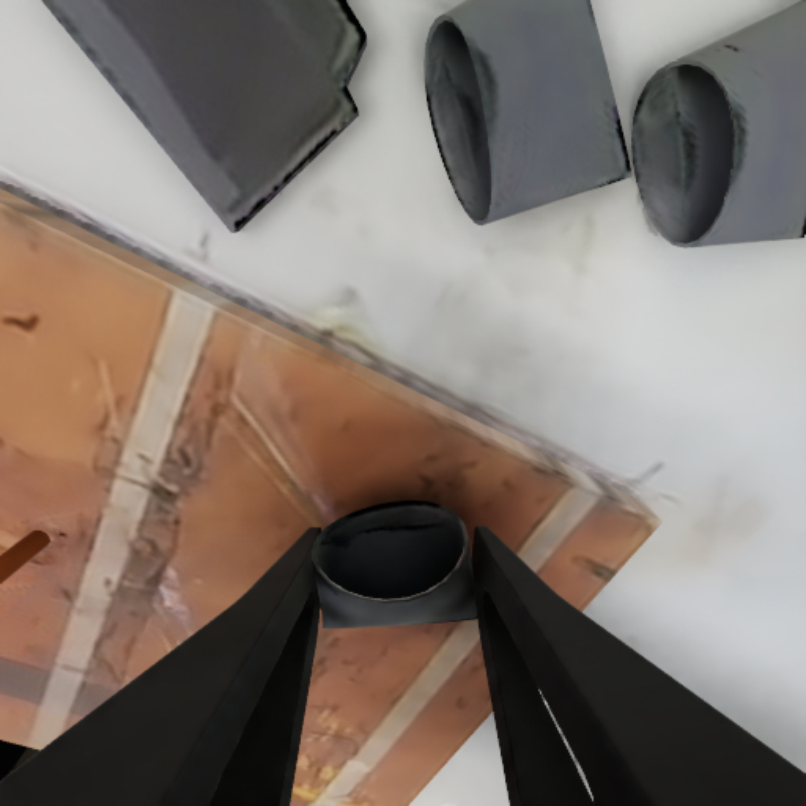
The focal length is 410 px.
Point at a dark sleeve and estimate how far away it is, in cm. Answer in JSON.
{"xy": [361, 580], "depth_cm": 10.7}
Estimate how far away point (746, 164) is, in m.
0.08
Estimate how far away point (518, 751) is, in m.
0.08
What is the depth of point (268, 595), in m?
0.07
